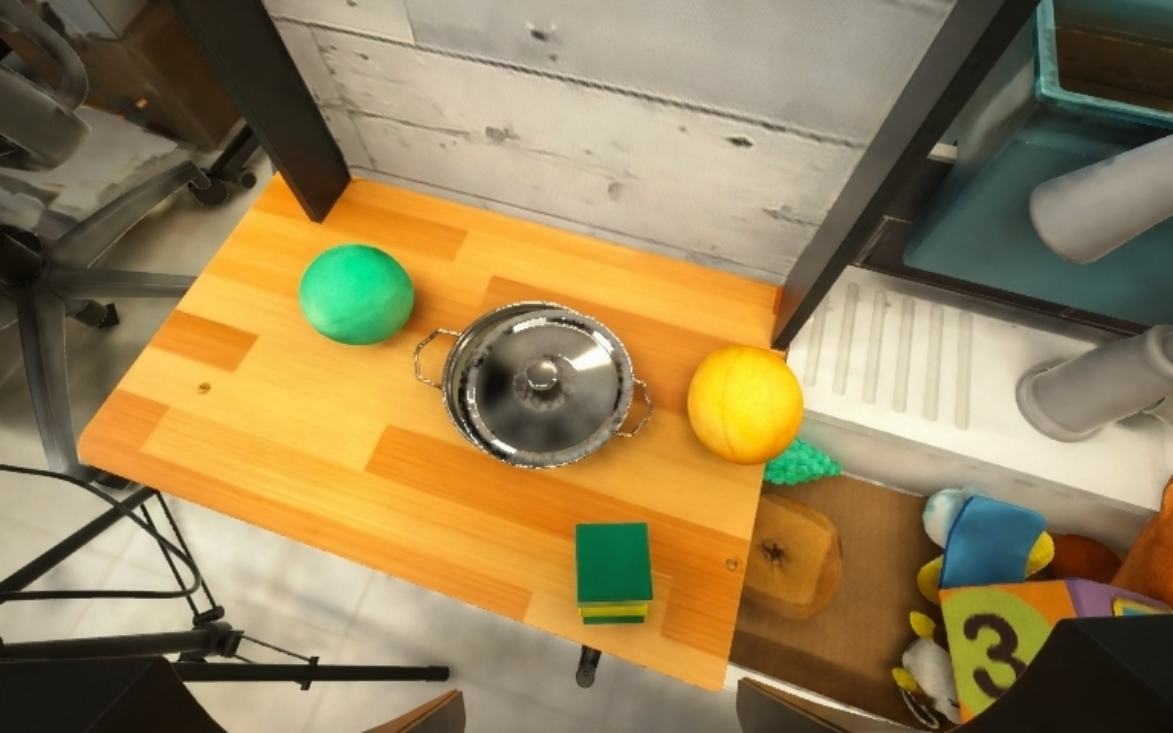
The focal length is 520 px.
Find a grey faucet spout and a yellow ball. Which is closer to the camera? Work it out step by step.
Grey faucet spout: at (1140, 184), depth ≈ 18.5 cm
Yellow ball: at (743, 394), depth ≈ 26.6 cm
Comparison: 18.5 < 26.6
Answer: grey faucet spout
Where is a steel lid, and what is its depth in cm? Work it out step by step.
Location: (533, 387)
Endpoints: (458, 389), (633, 389)
Size in the image = 633 - 458 = 175 px
Real size ≈ 9.9 cm
Distance = focal length · real size / size in the image = 520 · 9.9 / 175 = 29.4 cm
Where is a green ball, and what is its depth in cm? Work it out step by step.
Location: (344, 286)
Endpoints: (356, 244), (356, 344)
Size in the image = 344 - 244 = 100 px
Real size ≈ 5.8 cm
Distance = focal length · real size / size in the image = 520 · 5.8 / 100 = 30.2 cm
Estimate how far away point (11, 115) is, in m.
0.563
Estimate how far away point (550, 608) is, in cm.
27.5
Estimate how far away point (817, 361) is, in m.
0.335
